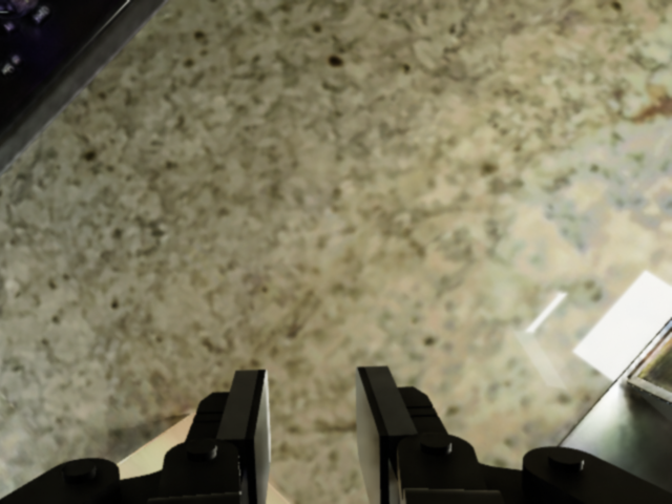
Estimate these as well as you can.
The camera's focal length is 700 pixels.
(1) What's the along-axis gap between the gripper tips and point (180, 386)?
Options: 0.22 meters | 0.40 meters
Solution: 0.40 meters
(2) Is point (401, 334) less than 0.19 meters away from the gripper tips or not?
Options: No | Yes
Solution: No
(3) Please report the distance between the fingertips and point (343, 378).
Options: 0.43 meters | 0.82 meters
Solution: 0.43 meters
(4) Which way, and how far, should the hand shift sideways to be centered on point (180, 386)?
Options: left: 0.10 meters | right: 0.10 meters
Solution: left: 0.10 meters
